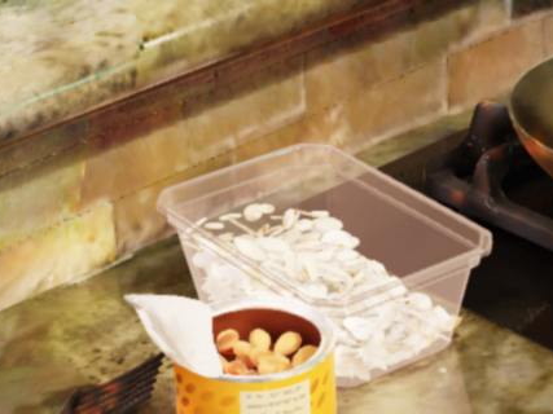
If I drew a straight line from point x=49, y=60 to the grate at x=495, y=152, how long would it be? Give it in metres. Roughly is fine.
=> As the crow flies, point x=49, y=60 to the grate at x=495, y=152 is 0.3 m.
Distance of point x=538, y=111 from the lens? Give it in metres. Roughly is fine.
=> Point x=538, y=111 appears at a camera distance of 1.3 m.
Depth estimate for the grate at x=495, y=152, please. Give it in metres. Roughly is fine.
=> The camera's distance to the grate at x=495, y=152 comes out to 1.3 m.
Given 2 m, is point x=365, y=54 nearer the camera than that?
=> Yes
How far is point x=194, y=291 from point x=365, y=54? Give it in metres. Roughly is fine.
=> Point x=194, y=291 and point x=365, y=54 sit about 0.2 m from each other.
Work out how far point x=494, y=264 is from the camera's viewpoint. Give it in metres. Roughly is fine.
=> The range from the camera to point x=494, y=264 is 1.3 m.
